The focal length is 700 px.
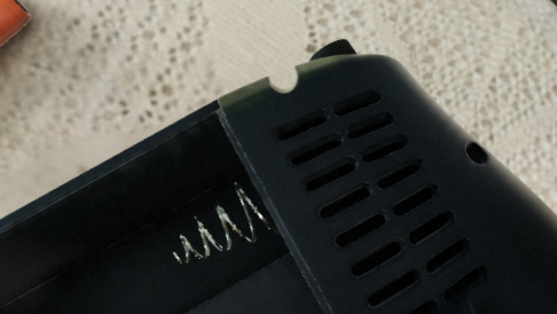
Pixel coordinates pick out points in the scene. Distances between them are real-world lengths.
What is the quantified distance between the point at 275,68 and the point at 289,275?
17.5 cm

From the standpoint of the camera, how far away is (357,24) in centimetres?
32.3

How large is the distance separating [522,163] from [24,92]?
0.23 meters

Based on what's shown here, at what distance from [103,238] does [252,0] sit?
16.8cm

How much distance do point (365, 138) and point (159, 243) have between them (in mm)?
89

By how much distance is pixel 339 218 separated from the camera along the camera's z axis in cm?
12.6

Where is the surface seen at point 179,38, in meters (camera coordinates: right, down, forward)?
(-0.045, -0.055, 0.328)

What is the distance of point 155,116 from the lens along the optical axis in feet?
1.07

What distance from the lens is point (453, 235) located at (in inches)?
5.20

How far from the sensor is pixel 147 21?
0.33 metres

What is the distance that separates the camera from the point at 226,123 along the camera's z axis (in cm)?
13.2

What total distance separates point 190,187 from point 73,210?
0.04m

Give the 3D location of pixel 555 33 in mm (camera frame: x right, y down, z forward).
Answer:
(131, -58, 317)

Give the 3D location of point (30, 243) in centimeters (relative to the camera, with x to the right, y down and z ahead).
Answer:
(-5.3, 1.8, 15.8)

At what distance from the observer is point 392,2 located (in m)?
0.32

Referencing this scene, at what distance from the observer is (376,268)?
0.12m

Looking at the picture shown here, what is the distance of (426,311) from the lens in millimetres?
129
